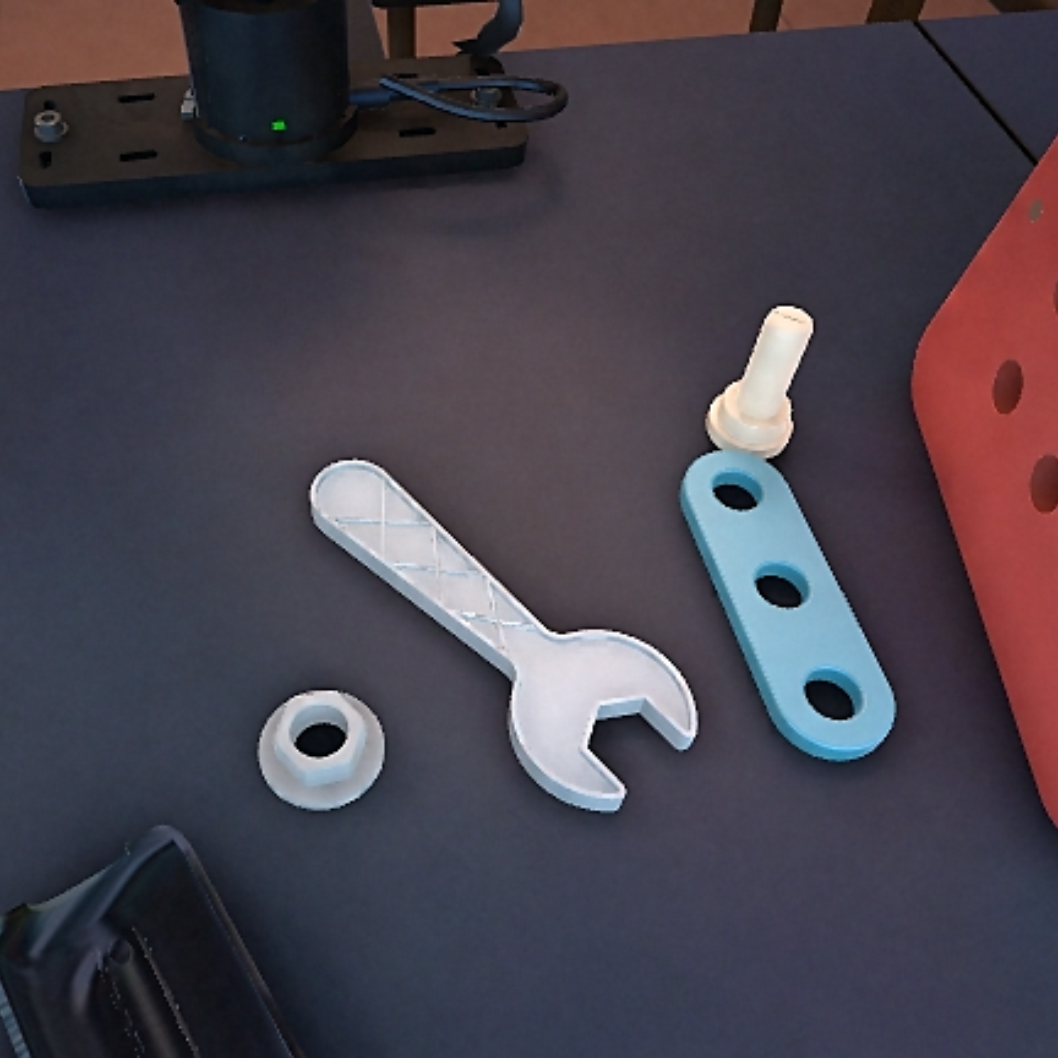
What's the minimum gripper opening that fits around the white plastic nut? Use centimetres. 3.2
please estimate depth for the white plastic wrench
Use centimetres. 27.1
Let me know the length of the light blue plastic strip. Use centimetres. 10.1
